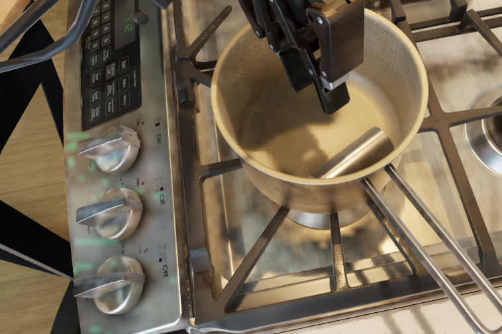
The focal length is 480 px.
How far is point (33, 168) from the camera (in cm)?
152.5
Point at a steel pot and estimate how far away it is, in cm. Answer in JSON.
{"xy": [386, 91], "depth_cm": 47.7}
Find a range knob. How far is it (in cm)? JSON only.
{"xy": [110, 157], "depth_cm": 49.8}
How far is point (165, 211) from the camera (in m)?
0.464
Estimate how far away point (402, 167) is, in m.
0.542
